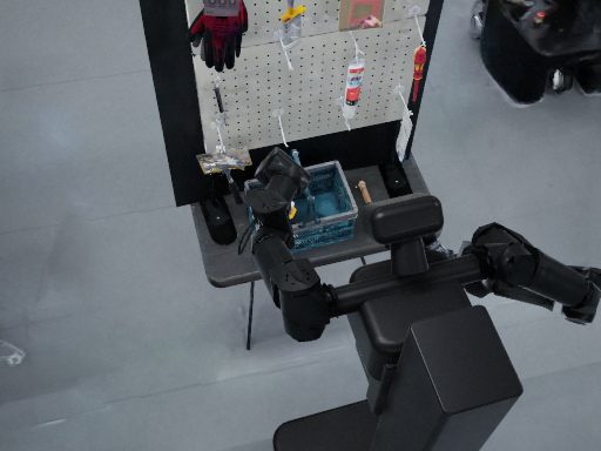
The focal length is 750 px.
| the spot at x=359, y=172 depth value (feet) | 8.0 |
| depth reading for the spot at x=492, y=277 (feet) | 5.2 |
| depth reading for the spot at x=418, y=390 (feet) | 4.5 |
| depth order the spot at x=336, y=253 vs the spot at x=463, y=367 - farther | spot at x=336, y=253 |
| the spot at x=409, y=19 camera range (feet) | 6.2 |
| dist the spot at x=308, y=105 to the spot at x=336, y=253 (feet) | 1.6 |
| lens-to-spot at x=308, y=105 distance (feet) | 6.8 |
